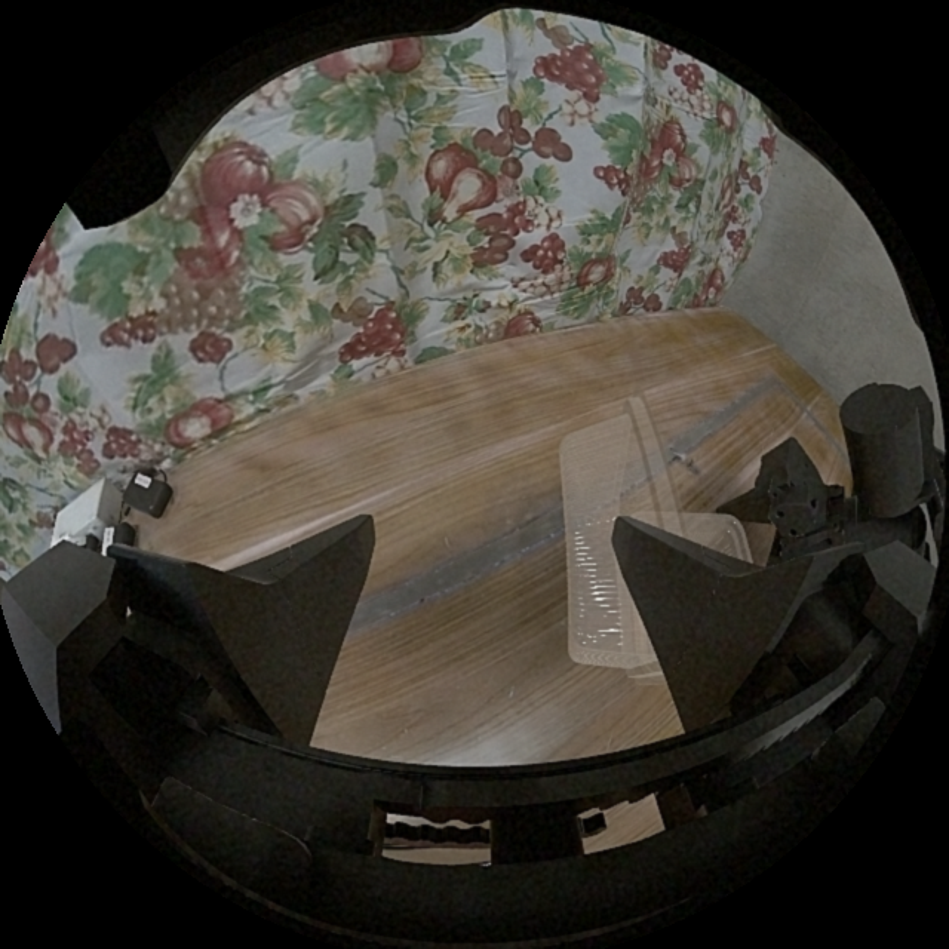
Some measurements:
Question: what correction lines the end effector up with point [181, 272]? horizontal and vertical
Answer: left: 26.4 centimeters / up: 16.3 centimeters

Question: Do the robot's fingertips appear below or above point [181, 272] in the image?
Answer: below

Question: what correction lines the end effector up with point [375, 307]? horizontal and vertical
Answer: left: 11.4 centimeters / up: 11.7 centimeters

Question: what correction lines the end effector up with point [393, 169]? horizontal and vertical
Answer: left: 7.8 centimeters / up: 24.1 centimeters

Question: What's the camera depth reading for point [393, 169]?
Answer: around 21.0 centimeters

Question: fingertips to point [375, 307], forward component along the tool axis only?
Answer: around 27.8 centimeters

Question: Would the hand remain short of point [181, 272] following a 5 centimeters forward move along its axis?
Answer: yes

